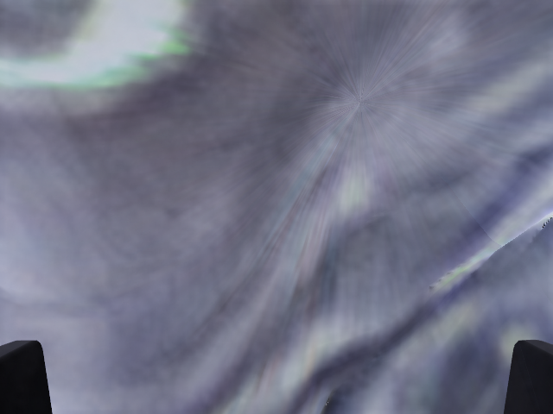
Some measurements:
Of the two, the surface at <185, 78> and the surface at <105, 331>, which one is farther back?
The surface at <105, 331>
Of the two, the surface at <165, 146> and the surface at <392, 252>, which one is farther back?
The surface at <392, 252>
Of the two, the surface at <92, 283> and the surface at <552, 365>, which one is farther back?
The surface at <92, 283>
